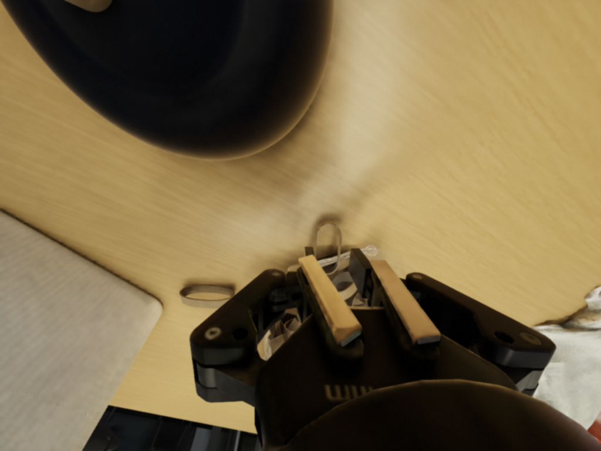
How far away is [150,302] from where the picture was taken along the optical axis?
245mm

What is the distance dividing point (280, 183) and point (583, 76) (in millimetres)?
234

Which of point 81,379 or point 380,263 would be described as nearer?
point 380,263

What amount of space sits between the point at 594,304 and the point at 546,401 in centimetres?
14.6

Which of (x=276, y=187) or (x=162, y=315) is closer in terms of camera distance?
(x=276, y=187)

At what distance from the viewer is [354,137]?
0.17 metres

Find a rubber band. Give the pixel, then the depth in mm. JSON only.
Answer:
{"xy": [202, 302], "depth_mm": 227}

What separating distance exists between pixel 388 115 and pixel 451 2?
2.66 inches

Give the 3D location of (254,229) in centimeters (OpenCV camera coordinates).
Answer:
(-4.6, 0.4, 21.0)

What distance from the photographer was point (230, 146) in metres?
0.12

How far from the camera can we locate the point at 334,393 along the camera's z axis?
0.06m

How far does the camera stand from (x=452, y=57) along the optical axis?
14.4 centimetres

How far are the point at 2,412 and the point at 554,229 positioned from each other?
47.2 cm

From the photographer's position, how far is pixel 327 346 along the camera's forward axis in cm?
7.1

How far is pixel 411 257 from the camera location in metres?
0.23

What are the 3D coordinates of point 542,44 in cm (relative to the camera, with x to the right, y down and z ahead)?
(16.3, -12.2, 14.1)

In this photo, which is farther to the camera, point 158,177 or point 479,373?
point 158,177

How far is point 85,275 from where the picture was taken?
0.700 feet
